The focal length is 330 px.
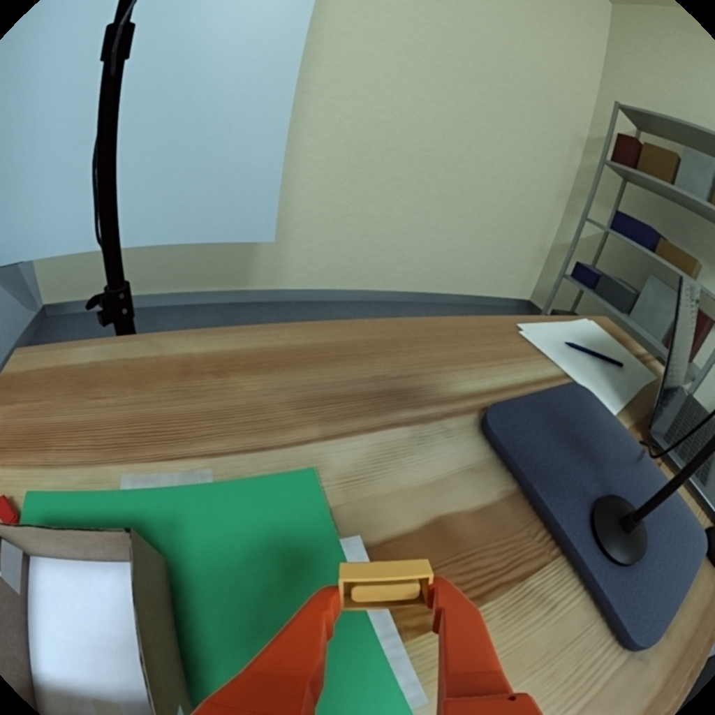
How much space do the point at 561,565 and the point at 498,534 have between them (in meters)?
0.067

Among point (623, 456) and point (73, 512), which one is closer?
point (73, 512)

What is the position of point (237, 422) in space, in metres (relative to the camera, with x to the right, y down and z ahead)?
(-0.106, 0.057, 0.273)

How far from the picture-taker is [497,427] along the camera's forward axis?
296 millimetres

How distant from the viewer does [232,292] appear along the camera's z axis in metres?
1.817

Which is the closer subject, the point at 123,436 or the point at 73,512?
the point at 73,512

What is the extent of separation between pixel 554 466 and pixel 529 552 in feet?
0.296

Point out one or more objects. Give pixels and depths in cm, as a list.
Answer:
- yellow toy brick (418, 574): 9.1 cm

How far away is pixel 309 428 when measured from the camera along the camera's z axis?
28.4cm

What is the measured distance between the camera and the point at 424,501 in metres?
0.241

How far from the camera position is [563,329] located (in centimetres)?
54.7

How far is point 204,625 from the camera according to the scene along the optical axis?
0.132 meters

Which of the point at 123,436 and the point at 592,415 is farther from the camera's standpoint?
the point at 592,415

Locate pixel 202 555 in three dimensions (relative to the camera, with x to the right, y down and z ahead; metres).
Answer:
(-0.099, 0.126, 0.168)

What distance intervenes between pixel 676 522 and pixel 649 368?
44.6cm

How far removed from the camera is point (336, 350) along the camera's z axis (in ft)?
1.248

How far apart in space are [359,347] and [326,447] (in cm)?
15.4

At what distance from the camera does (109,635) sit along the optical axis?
0.102 m
